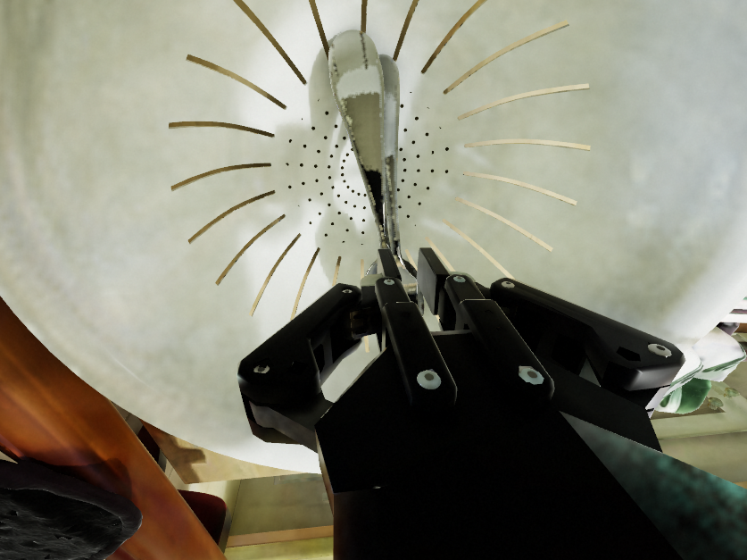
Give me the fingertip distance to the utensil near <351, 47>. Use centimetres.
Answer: 12.1 centimetres
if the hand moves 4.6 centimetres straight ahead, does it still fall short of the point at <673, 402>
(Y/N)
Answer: Y
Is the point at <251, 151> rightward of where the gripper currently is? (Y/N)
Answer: N
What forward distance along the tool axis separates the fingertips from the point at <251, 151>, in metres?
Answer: 0.056 metres
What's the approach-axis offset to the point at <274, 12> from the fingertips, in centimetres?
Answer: 2.4 centimetres
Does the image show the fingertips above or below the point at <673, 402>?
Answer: above
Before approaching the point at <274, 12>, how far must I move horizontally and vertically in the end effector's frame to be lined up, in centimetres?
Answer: left by 6.4 centimetres, up by 11.7 centimetres
